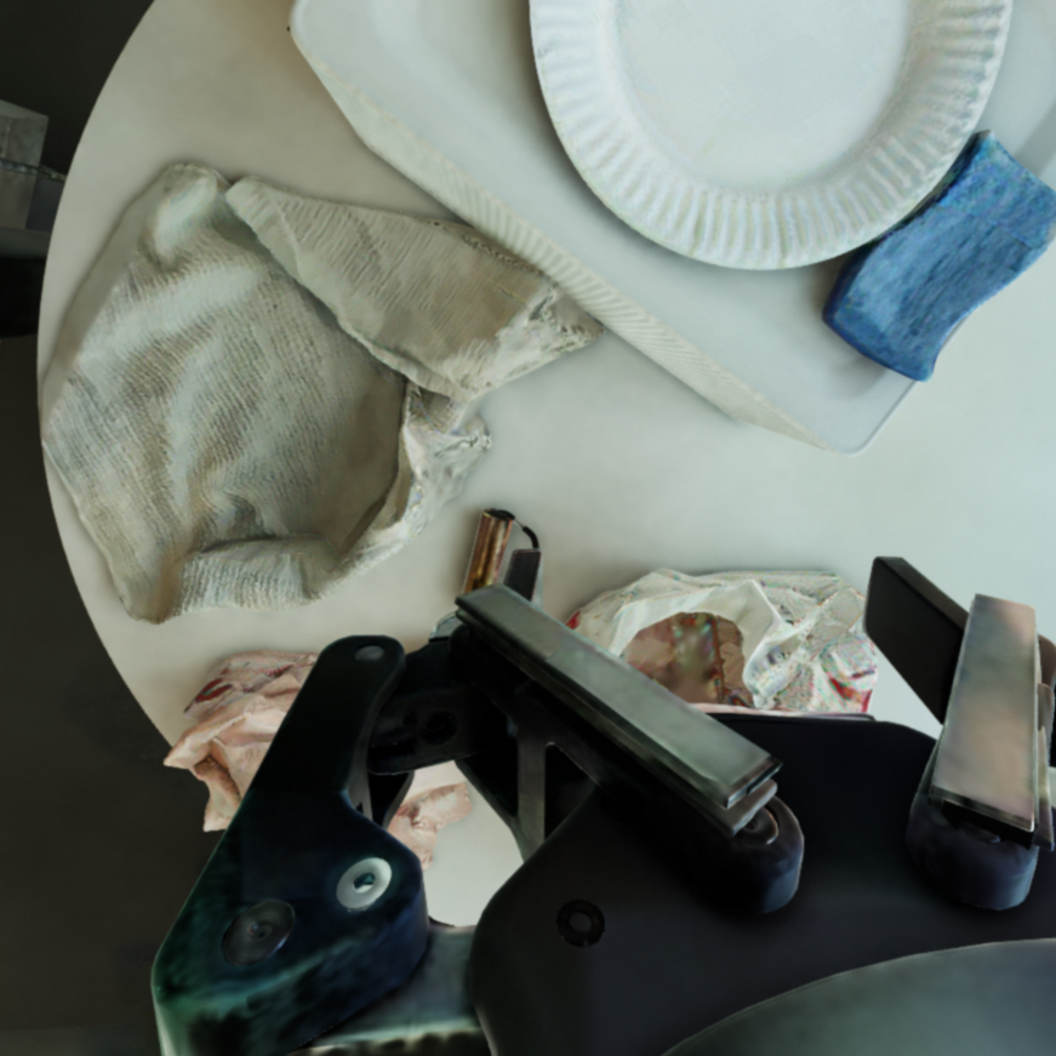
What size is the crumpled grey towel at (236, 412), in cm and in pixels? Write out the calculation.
Real size ~ 33.8 cm
Endpoints: (105, 559), (414, 214)
Size in pixels = sqrt((414 - 105)**2 + (559 - 214)**2) = 463 px
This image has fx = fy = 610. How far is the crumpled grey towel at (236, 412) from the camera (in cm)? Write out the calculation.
Depth = focal length * real size / size in pixels = 610 * 33.8 / 463 = 44.5 cm
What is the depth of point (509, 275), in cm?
40.8
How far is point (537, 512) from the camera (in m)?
0.493
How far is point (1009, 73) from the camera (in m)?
0.306
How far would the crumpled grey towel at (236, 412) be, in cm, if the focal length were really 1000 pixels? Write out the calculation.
Depth = focal length * real size / size in pixels = 1000 * 33.8 / 463 = 73.0 cm
